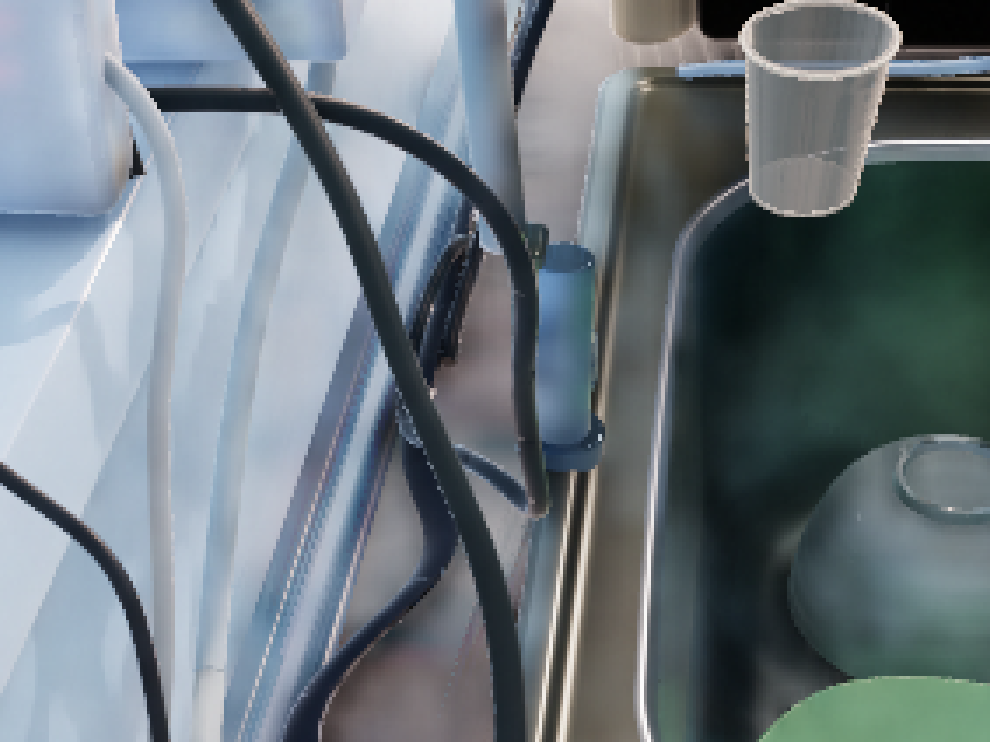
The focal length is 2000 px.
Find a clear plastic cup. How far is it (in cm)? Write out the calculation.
Pixel: (820, 85)
Opposite edges: (818, 0), (818, 217)
Span in the image = 217 − 0 = 217 px
Actual span ≈ 9.4 cm
Distance = focal length × actual span / span in the image = 2000 × 9.4 / 217 = 86.6 cm
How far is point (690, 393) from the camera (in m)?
0.89
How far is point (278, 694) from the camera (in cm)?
67.8
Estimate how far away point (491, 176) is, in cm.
71.7
